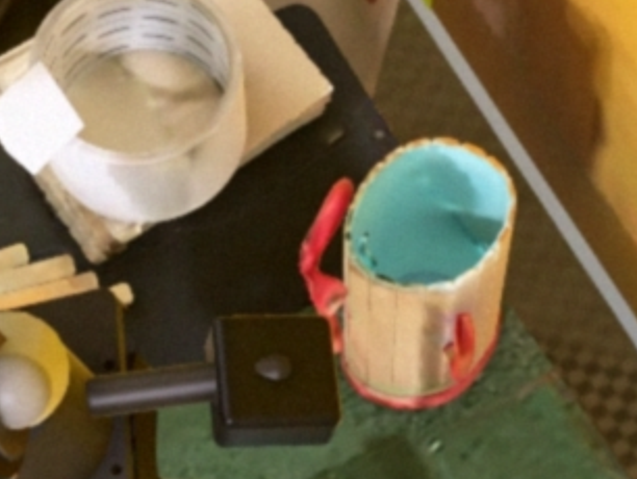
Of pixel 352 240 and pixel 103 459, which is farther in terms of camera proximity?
pixel 352 240

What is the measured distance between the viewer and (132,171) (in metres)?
0.957

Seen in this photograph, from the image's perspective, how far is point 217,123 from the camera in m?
0.958

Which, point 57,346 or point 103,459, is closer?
point 57,346

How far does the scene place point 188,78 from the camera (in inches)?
40.83

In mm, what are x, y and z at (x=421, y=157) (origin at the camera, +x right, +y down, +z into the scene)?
(43, -35, 910)

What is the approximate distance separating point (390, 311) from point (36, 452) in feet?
0.717

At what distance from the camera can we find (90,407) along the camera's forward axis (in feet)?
2.427

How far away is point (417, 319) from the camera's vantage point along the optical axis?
0.900m

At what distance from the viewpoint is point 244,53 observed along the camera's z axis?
104.2 cm

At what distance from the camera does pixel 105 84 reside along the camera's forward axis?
1037 millimetres

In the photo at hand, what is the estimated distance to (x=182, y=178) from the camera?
97.3 centimetres

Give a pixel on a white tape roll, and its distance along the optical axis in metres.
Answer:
(148, 194), 0.979 metres

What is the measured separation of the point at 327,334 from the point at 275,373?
25 millimetres

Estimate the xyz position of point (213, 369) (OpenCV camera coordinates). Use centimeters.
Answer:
(-3.6, 4.4, 73.9)

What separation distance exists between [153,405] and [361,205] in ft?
0.611

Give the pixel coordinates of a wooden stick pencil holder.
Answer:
(446, 307)

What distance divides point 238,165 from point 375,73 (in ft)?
0.410

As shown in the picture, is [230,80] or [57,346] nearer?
[57,346]
